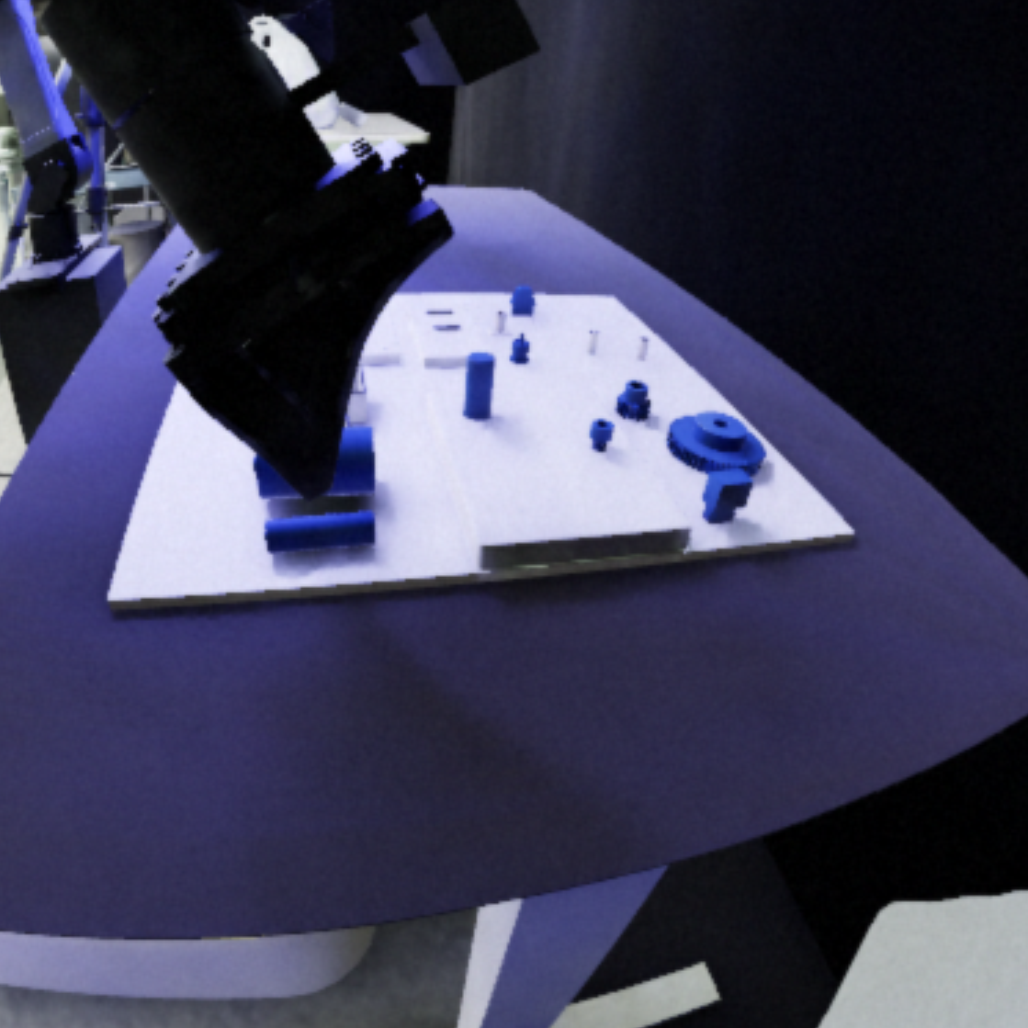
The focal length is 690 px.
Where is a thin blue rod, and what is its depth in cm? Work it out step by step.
Location: (301, 533)
Edges: (264, 537), (374, 527)
Size in the image = sqrt((374 - 264)^2 + (537 - 527)^2) = 110 px
Actual size: about 4.9 cm
Distance from the camera = focal length * actual size / size in the image = 690 * 4.9 / 110 = 30.7 cm
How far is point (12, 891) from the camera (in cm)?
15.7
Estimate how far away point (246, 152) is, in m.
0.178
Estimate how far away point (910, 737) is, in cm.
24.7
